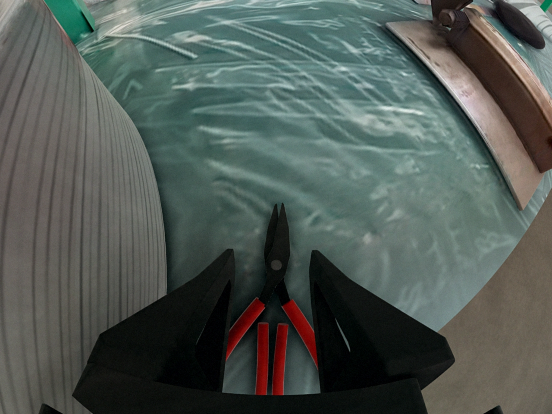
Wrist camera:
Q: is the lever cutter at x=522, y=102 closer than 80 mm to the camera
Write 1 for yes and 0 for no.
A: 0
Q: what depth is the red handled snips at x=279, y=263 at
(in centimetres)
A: 12.4 cm
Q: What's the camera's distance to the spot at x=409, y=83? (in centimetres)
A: 16.8 cm
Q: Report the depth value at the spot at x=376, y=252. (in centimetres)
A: 13.4 cm
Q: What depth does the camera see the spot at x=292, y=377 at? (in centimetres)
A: 11.6 cm
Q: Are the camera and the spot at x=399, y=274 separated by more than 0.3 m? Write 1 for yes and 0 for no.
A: 0
